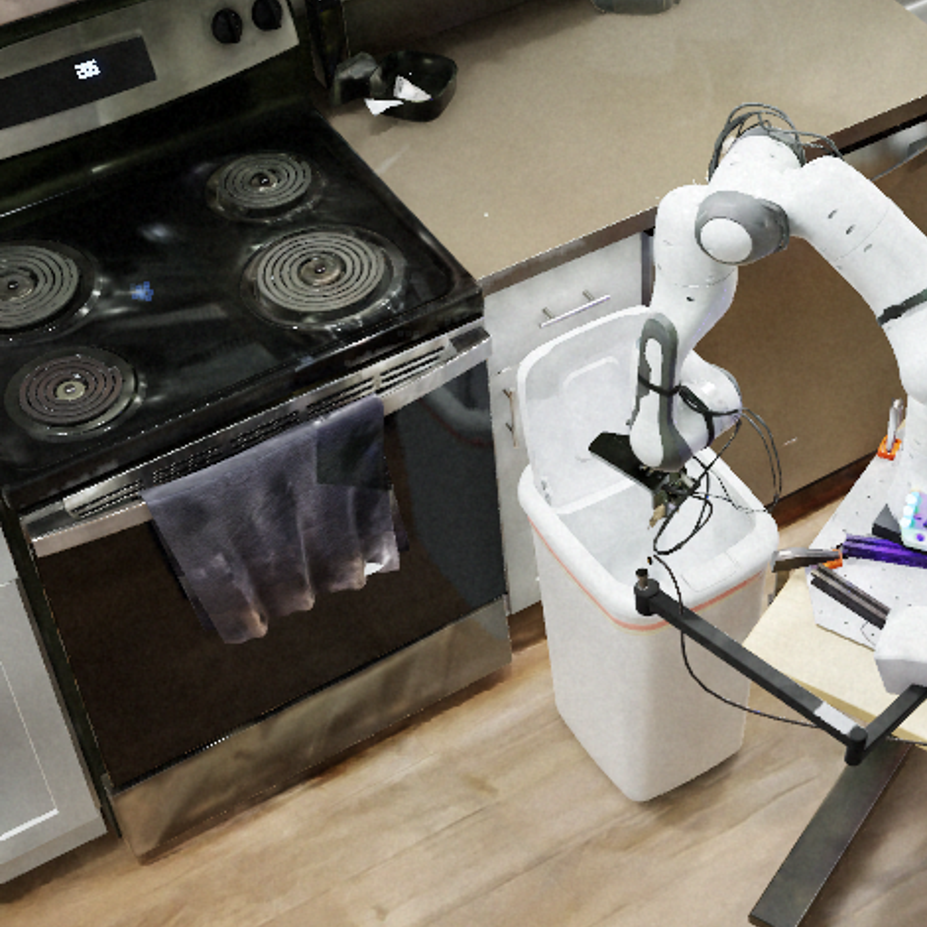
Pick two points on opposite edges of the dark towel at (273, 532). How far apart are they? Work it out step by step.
Actual size ≈ 35.2 cm
Edges: (177, 574), (391, 483)
Size in the image = √((391 - 177)² + (574 - 483)²) = 233 px
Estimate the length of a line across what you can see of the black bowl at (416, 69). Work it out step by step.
Actual size ≈ 14.4 cm
Edges: (368, 78), (454, 92)
Size in the image = √((454 - 368)² + (92 - 78)²) = 87 px
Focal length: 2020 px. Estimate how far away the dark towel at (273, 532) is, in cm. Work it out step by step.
Depth = focal length × actual size / size in the image = 2020 × 35.2 / 233 = 305.2 cm
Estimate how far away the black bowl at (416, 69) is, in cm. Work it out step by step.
Depth = focal length × actual size / size in the image = 2020 × 14.4 / 87 = 334.3 cm
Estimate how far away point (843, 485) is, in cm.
401.9
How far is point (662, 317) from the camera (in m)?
2.727
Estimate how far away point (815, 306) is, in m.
3.558
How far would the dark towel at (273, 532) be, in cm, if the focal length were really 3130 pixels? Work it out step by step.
Depth = focal length × actual size / size in the image = 3130 × 35.2 / 233 = 472.9 cm
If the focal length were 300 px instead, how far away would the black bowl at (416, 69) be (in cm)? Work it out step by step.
Depth = focal length × actual size / size in the image = 300 × 14.4 / 87 = 49.7 cm
